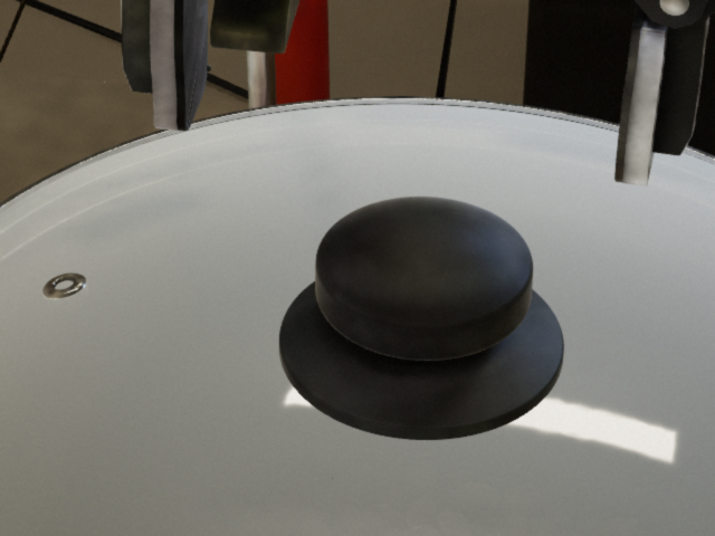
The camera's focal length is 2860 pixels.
Along the viewing direction, how far away is point [389, 64]? Round it.
Answer:
2.3m
Point [24, 178] is how far from the camera? Round it.
Answer:
2.1m
Give me the depth of point [383, 420]. Round it.
Answer:
0.6m
distance camera point [465, 91]
Round it.
Answer:
2.2m
Which object has the greater depth, point [609, 74] or point [45, 55]?
Answer:
Point [45, 55]
